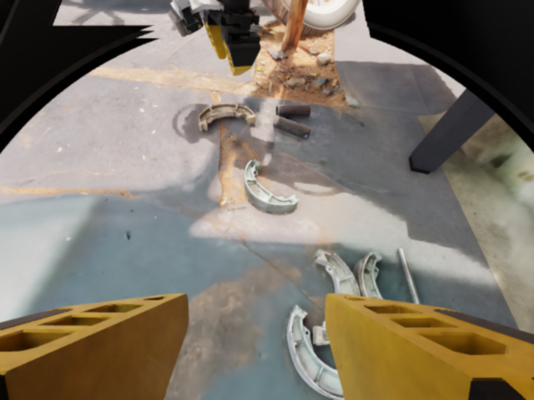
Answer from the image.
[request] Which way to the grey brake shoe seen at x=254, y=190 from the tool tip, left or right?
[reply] Left, as far as I can tell.
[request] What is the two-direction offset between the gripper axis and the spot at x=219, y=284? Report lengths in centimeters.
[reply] It's 6.4 centimeters to the left and 11.7 centimeters down in the gripper's frame.
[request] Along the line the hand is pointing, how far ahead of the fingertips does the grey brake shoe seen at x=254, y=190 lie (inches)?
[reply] 12.9 inches ahead.
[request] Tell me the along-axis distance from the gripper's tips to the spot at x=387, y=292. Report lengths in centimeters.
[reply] Something like 24.3 centimeters.
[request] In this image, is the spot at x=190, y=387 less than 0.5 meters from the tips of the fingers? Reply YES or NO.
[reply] YES
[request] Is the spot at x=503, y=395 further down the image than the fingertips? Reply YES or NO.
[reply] YES.
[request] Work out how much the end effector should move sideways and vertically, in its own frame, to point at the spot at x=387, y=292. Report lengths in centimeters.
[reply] In gripper coordinates, pointing the fingers straight at the spot at x=387, y=292 calls for a shift of 18.6 centimeters to the right and 13.6 centimeters down.
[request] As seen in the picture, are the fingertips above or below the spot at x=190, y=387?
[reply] The fingertips appear above the spot at x=190, y=387 in the picture.
